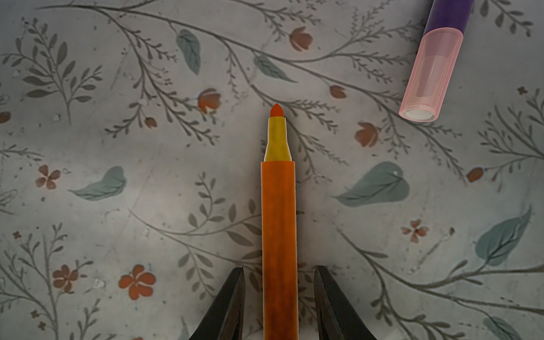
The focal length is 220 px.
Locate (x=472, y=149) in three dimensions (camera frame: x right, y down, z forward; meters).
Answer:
(0.093, -0.010, 0.103)

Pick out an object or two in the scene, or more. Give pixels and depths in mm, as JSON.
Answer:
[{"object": "pink pen cap", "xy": [433, 75], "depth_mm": 89}, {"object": "orange pen", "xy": [284, 186], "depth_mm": 90}, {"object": "purple pen", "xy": [454, 18], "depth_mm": 90}]

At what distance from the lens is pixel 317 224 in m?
0.105

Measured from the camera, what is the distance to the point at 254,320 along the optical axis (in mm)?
104

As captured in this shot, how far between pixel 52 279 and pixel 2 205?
45 mm

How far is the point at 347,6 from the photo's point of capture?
10.8 cm

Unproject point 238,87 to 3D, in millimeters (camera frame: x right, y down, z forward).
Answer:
(-16, -40, 108)

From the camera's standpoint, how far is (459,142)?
0.340 feet

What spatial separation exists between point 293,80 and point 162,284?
11.6 centimetres

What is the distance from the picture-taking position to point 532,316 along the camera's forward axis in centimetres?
10.0

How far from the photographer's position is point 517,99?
0.339 ft

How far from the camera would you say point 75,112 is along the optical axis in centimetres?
11.0

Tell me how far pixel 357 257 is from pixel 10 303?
0.554 ft

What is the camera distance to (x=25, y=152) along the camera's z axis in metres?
0.111
